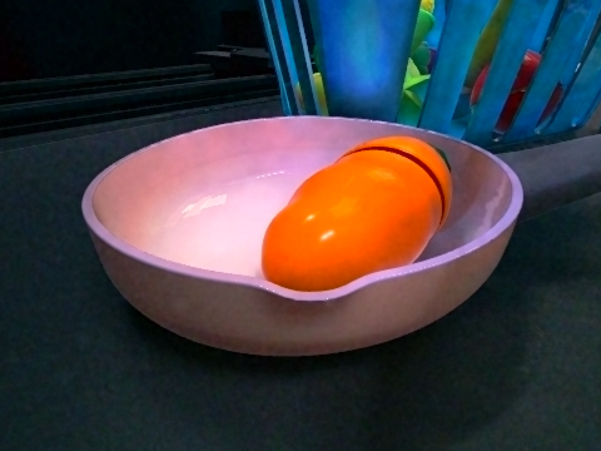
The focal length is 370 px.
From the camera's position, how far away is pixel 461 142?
4.90 inches

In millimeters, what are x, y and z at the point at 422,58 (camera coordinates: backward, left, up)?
(-245, -82, 112)

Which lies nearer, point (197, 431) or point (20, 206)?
point (197, 431)

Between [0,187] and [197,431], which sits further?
[0,187]

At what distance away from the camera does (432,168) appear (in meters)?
0.098

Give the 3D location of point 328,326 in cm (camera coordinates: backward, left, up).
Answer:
(-6.5, -0.5, -1.8)

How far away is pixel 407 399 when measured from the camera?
77mm

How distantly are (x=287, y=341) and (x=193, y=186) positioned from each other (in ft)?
0.311

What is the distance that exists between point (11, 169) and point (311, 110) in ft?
0.565

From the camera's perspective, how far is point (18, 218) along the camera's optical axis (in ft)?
0.530

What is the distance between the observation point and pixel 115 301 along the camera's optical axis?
0.110 m

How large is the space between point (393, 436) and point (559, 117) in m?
0.216

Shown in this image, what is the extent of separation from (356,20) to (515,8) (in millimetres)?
69

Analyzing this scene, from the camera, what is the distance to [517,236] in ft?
0.425

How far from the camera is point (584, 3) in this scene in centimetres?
16.0

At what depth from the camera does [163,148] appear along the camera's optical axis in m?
0.135

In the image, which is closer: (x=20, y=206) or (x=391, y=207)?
(x=391, y=207)

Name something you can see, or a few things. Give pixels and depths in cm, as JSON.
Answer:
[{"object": "toy carrot", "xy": [420, 149], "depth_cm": 10.1}]
